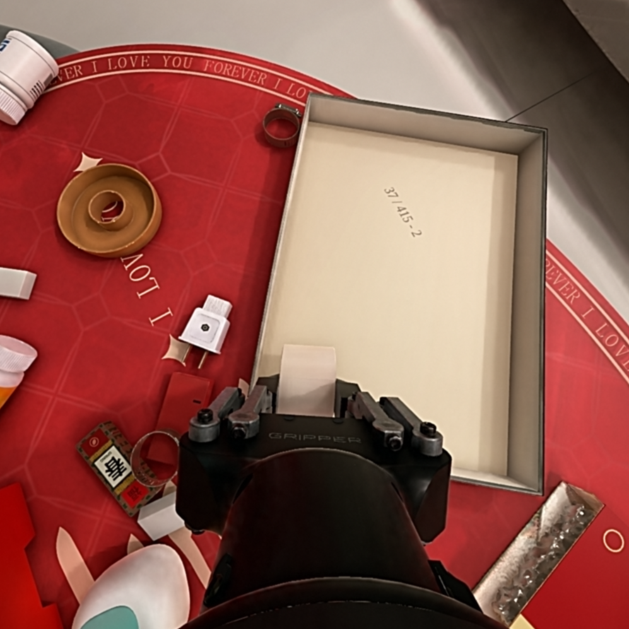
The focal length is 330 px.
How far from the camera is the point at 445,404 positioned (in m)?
0.274

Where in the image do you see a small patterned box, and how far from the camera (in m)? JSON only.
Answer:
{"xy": [107, 446], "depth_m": 0.243}

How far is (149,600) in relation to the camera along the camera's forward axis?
0.660ft

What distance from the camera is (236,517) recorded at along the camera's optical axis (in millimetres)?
75

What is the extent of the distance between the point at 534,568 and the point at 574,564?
0.083 feet

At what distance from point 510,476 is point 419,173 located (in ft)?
0.869

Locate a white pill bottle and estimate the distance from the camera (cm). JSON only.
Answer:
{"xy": [26, 61], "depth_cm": 26.7}

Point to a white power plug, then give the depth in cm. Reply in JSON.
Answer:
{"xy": [212, 319], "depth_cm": 25.6}

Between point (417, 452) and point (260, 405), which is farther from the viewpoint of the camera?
point (260, 405)

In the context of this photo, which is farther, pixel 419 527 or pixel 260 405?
pixel 260 405

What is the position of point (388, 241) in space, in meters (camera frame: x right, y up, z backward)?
(0.067, 0.069, -0.293)

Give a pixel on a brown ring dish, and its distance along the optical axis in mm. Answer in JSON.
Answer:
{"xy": [120, 183], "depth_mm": 286}

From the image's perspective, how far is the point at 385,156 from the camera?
0.306 metres

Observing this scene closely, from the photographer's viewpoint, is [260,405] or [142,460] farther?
[142,460]

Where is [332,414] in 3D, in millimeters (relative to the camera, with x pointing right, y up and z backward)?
(11, -60, -206)

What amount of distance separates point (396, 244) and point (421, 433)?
20.9 cm

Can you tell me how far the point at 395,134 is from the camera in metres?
0.309

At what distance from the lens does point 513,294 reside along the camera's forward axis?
0.953 ft

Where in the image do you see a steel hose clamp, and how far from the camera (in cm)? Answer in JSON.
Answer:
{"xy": [135, 463], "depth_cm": 23.3}

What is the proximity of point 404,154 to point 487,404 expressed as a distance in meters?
0.234

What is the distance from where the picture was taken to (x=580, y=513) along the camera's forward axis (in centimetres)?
25.8

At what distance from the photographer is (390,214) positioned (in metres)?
0.297
